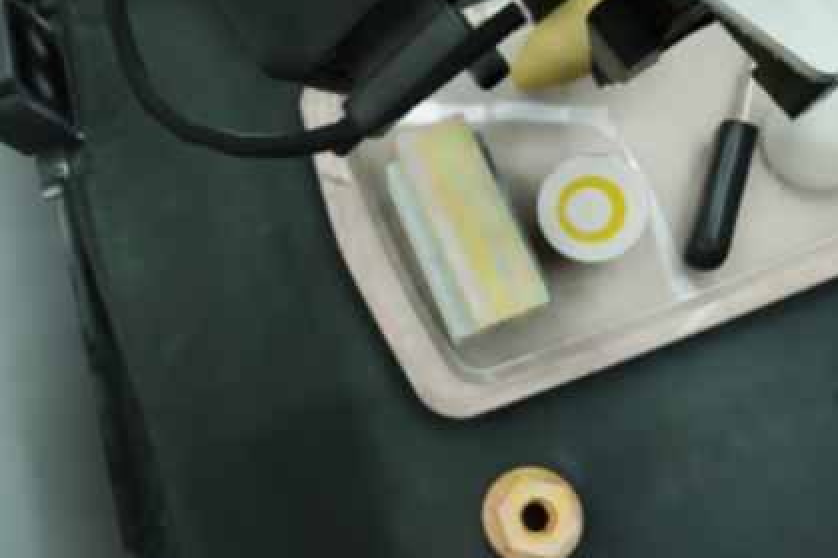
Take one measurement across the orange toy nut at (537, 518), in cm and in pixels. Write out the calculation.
Physical size ~ 3.4 cm
Edges: (482, 518), (582, 518)
Apparent size = 582 - 482 = 100 px
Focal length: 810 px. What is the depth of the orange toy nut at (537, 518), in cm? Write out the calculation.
Distance from the camera = focal length * physical size / apparent size = 810 * 3.4 / 100 = 27.5 cm
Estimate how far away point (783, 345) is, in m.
0.293
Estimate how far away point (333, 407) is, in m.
0.301
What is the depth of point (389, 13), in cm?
14.6
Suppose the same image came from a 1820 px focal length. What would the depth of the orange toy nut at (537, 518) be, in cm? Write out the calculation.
Distance from the camera = focal length * physical size / apparent size = 1820 * 3.4 / 100 = 61.9 cm
